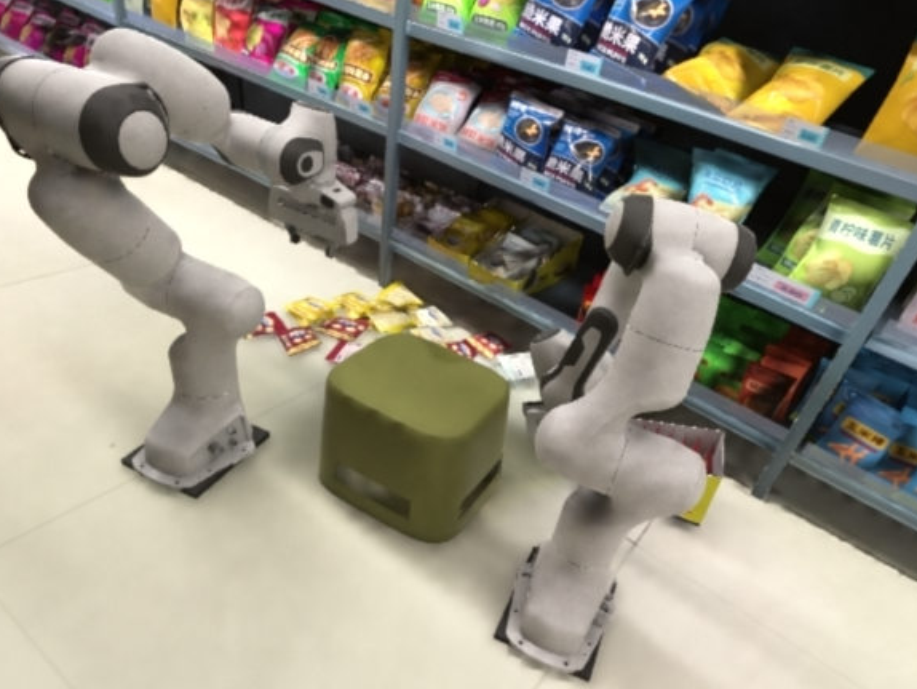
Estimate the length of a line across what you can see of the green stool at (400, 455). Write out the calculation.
True size ≈ 35.7 cm
Opposite edges: (370, 516), (453, 350)
Size in pixels = √((453 − 370)² + (516 − 350)²) = 186 px
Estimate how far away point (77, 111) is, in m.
0.671
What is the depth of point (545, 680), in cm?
94.9
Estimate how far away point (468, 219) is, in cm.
170.9
